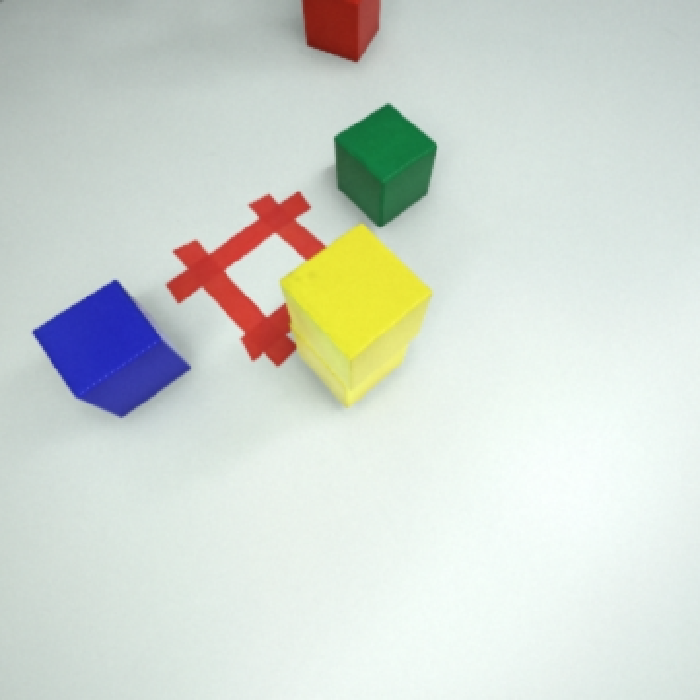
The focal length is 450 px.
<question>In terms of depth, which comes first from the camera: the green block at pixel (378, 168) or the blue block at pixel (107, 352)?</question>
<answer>the blue block</answer>
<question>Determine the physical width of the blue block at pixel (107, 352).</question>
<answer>5.8 centimeters</answer>
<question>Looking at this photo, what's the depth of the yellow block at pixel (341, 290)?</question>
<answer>19.6 centimeters</answer>
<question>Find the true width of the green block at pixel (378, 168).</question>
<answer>7.3 centimeters</answer>
